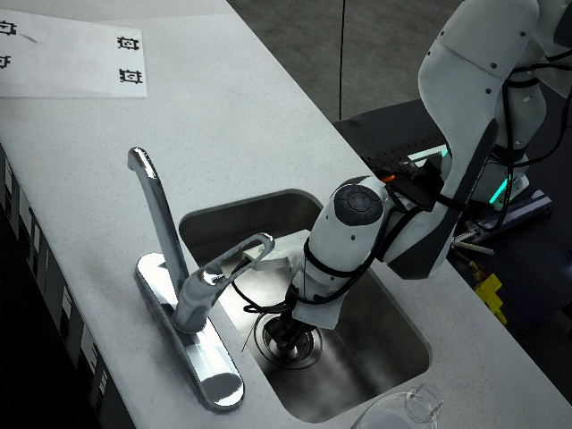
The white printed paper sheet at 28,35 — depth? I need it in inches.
47.8 inches
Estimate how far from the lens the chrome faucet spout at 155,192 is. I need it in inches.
34.3 inches
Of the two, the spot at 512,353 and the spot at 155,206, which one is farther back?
the spot at 512,353
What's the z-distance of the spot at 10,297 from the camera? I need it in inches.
53.4 inches
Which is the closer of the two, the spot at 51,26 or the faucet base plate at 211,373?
the faucet base plate at 211,373
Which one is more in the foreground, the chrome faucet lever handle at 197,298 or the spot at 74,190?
the chrome faucet lever handle at 197,298
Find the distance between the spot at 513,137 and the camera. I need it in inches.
51.1 inches
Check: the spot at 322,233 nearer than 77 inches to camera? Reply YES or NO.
YES
